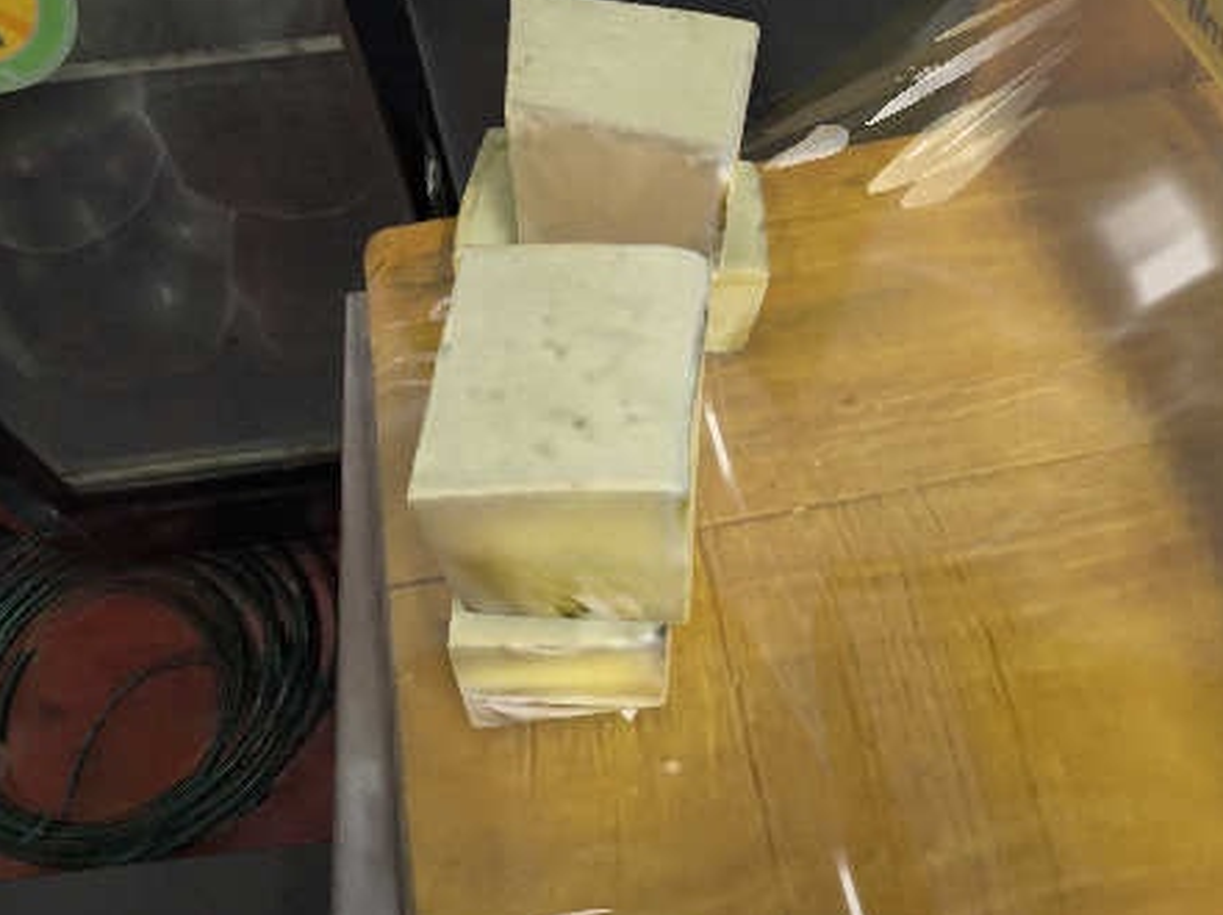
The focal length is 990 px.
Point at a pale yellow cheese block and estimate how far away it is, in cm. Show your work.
Pixel: (633, 137)
Edge pixels: (505, 114), (740, 150)
Apparent size = √((740 - 505)² + (150 - 114)²) = 238 px
Actual size ≈ 7.7 cm
Depth = focal length · actual size / apparent size = 990 · 7.7 / 238 = 32.0 cm
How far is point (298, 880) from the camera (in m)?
0.901
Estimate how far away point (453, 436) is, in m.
0.235
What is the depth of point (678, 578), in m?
0.252
